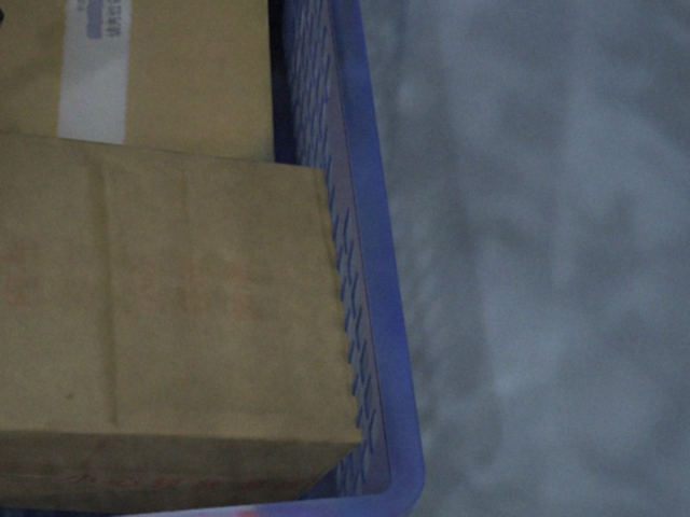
Give the depth of the blue plastic crate at (344, 128) relative to the camera. In cm, please.
104.5 cm

How far does the surface at (247, 246) lie from the point of view of this shot, in cm?
110.2 cm

Depth estimate for the surface at (180, 105), please. In cm, please.
117.1 cm

Tell me the distance between the surface at (247, 246) and the blue plastic crate at (344, 128). In cm, please.
10.6 cm

How far does the camera sit from the surface at (214, 245), in cm?
109.1 cm

The surface at (192, 211) — depth, in cm?
109.6 cm

